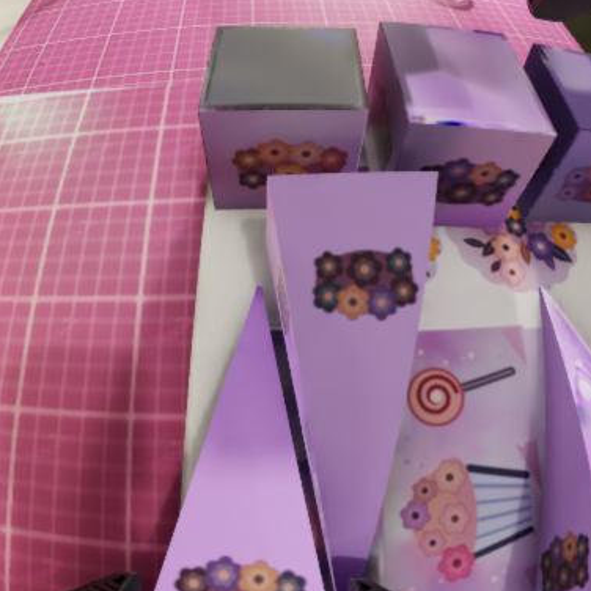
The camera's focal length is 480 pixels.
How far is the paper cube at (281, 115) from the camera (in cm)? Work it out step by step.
Real size ≈ 6.0 cm
Opposite edges: (199, 119), (367, 111)
Apparent size = √((367 - 199)² + (119 - 111)²) = 168 px
Depth = focal length × real size / apparent size = 480 × 6.0 / 168 = 17.1 cm
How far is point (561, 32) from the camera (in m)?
0.312
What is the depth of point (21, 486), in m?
0.149
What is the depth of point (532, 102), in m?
0.161
